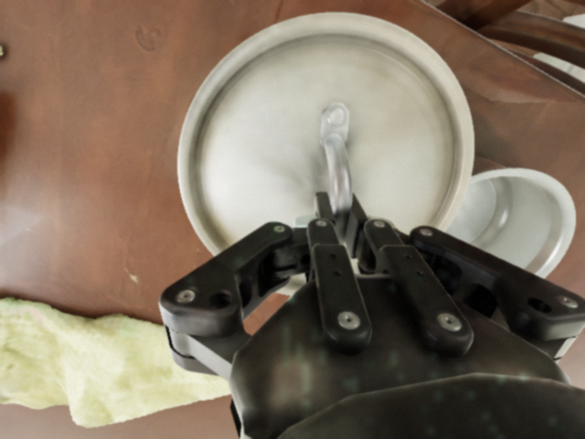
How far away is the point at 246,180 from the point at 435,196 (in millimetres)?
132

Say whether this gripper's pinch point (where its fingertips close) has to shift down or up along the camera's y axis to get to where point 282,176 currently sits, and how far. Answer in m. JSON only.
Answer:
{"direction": "up", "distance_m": 0.019}

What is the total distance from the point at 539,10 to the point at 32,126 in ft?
4.266

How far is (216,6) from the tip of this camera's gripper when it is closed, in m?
0.202

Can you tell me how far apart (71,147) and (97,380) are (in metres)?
0.298

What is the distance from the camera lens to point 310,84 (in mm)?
162

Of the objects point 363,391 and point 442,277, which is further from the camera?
point 442,277

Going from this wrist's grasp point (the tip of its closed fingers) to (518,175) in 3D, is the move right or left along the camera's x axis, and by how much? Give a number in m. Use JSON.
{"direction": "right", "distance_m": 0.159}

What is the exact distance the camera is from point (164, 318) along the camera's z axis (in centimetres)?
8.2

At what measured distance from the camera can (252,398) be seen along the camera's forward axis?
61 mm

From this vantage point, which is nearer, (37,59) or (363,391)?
(363,391)

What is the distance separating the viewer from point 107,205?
1.047ft

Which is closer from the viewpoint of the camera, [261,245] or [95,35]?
[261,245]

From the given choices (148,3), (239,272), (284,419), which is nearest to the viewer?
(284,419)

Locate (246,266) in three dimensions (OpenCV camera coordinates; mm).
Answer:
(-16, 16, 99)

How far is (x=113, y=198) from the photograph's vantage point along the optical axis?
12.43 inches

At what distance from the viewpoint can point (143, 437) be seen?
0.538 meters

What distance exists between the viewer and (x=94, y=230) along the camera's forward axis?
33.3 cm

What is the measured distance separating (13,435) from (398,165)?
79.4 centimetres

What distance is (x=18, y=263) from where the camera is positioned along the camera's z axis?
352 millimetres

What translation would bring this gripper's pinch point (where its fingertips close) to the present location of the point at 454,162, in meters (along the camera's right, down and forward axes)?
(0.085, -0.031, 0.023)

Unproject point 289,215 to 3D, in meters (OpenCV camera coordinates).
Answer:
(-0.002, -0.003, 0.194)

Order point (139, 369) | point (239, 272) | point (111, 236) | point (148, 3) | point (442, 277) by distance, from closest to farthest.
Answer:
point (239, 272), point (442, 277), point (148, 3), point (111, 236), point (139, 369)

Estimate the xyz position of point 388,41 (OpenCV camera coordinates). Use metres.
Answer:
(0.051, -0.096, 0.155)

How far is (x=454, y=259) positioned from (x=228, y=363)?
0.290 ft

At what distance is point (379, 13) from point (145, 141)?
9.64 inches

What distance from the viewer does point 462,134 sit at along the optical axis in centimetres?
17.7
